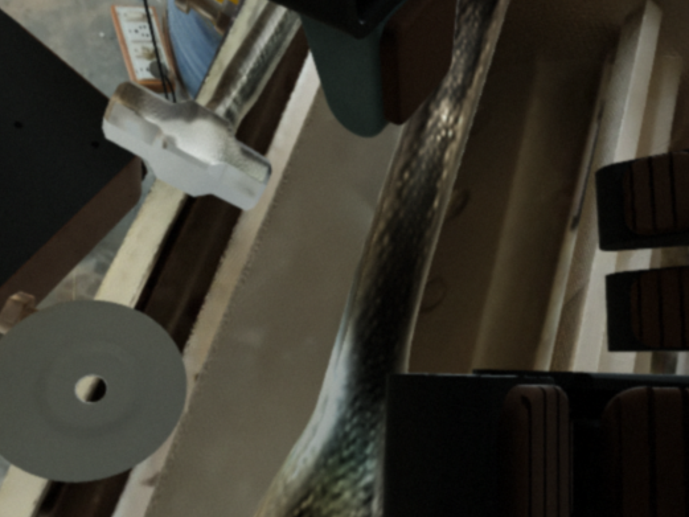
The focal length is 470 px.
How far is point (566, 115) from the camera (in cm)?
46.1
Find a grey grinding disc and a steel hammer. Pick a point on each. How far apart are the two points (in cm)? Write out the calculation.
Grey grinding disc: at (128, 349), depth: about 28.8 cm
Steel hammer: at (183, 158), depth: about 28.4 cm
Offset across the image: about 12.2 cm
Depth offset = 28.8 - 28.4 = 0.4 cm
Distance = sqrt(offset across the image^2 + depth offset^2) = sqrt(12.2^2 + 0.4^2) = 12.2 cm
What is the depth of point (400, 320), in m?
0.09
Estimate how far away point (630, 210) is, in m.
0.11
